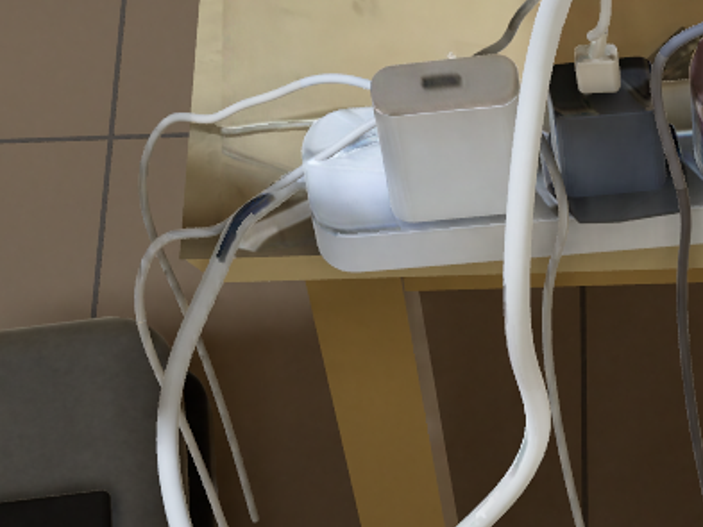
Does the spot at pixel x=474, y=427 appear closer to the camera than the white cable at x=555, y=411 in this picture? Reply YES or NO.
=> NO
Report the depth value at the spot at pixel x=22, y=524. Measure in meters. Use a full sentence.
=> Seen from the camera, the spot at pixel x=22, y=524 lies at a depth of 1.69 m.
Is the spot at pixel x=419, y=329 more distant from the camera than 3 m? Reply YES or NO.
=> NO
